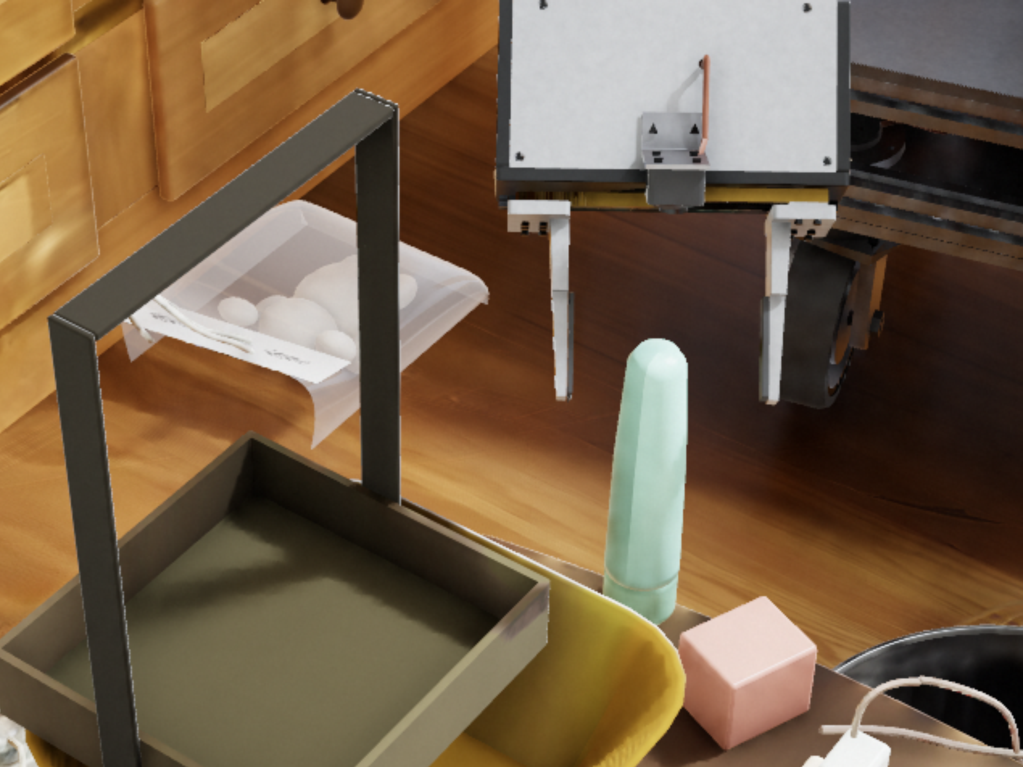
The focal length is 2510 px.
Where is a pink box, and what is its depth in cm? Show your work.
Location: (756, 695)
Endpoints: (720, 615), (774, 726)
Span in pixels = √((774 − 720)² + (726 − 615)²) = 123 px
Actual span ≈ 5.6 cm
Depth = focal length × actual span ÷ span in pixels = 2510 × 5.6 ÷ 123 = 114.3 cm
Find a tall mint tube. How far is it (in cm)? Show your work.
Location: (648, 574)
Endpoints: (612, 478), (684, 483)
Span in pixels = √((684 − 612)² + (483 − 478)²) = 72 px
Actual span ≈ 3.3 cm
Depth = focal length × actual span ÷ span in pixels = 2510 × 3.3 ÷ 72 = 115.0 cm
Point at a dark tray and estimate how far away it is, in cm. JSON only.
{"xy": [276, 629], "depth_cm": 107.1}
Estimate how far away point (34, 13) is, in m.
1.81
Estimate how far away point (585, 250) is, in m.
2.18
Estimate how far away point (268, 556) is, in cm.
110.4
